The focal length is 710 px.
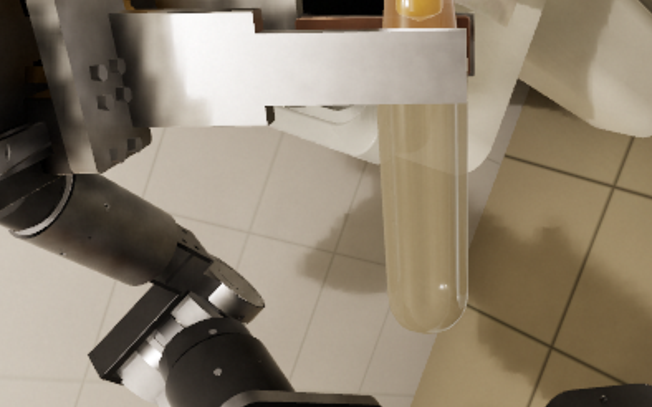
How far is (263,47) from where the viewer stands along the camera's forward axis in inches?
6.64

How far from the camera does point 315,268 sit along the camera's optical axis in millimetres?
1410

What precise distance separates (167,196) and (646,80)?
0.867m

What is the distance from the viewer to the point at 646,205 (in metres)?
1.329

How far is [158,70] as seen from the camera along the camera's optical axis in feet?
0.577

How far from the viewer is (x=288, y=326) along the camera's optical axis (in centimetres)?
140.9

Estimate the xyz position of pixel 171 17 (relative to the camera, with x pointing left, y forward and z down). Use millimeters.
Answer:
(33, 171, -41)

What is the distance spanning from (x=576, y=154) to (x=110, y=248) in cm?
108.7

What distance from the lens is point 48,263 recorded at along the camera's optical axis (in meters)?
1.127

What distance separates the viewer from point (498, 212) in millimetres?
1611

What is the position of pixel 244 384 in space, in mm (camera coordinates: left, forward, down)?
(81, 719, 183)

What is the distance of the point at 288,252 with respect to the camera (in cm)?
136.4

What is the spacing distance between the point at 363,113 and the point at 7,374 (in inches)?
28.60

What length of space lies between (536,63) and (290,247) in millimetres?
562

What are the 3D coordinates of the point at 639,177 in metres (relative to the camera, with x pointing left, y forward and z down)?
(-0.629, 1.355, -0.055)

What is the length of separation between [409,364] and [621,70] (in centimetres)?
82.2

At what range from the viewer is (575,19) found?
43.19 inches
